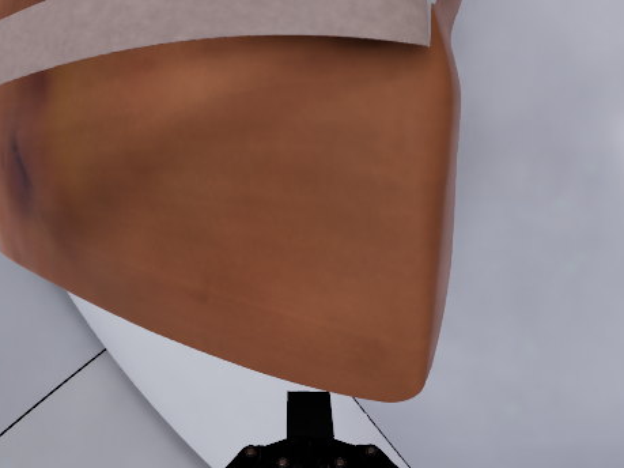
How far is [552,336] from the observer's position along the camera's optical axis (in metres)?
0.20

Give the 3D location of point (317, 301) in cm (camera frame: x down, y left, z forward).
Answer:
(1.5, -0.1, 7.5)

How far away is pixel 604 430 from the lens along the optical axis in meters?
0.20

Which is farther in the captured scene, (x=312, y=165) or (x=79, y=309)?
(x=79, y=309)

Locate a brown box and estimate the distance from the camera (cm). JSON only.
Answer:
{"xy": [286, 147], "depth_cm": 6.2}

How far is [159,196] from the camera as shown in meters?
0.08

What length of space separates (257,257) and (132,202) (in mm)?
42

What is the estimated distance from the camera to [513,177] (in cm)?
18.0

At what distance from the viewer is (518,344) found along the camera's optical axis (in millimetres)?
213

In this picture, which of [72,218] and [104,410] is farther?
[104,410]

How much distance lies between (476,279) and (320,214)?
18.4cm

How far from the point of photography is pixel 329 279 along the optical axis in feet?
0.23

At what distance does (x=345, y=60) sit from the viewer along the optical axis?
0.175ft

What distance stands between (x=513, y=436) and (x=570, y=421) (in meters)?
0.05

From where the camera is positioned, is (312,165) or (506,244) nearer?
(312,165)

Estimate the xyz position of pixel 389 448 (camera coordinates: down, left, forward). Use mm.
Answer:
(218, -83, 309)

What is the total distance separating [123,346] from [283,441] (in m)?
0.48

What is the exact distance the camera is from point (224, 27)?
4.0 cm
